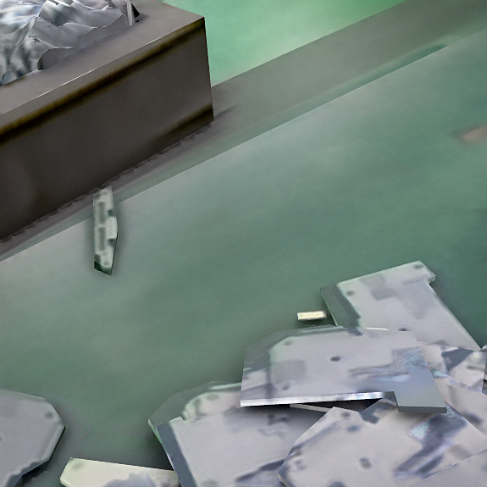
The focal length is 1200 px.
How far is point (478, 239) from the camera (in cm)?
40.1
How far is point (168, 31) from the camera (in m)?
0.432
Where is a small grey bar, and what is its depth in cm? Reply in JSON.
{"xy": [102, 203], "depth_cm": 41.4}
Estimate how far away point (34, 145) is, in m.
0.403
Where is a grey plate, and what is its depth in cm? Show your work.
Pixel: (351, 359)
Edges: (243, 363), (430, 370)
Span in pixels = sqrt((430 - 243)^2 + (370 - 363)^2) = 187 px
Physical span ≈ 5.2 cm
Depth = focal length * physical span / span in pixels = 1200 * 5.2 / 187 = 33.4 cm
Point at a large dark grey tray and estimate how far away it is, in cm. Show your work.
Pixel: (118, 94)
Edges: (63, 58), (125, 169)
Span in pixels = sqrt((125 - 63)^2 + (169 - 58)^2) = 127 px
Physical span ≈ 4.7 cm
Depth = focal length * physical span / span in pixels = 1200 * 4.7 / 127 = 44.4 cm
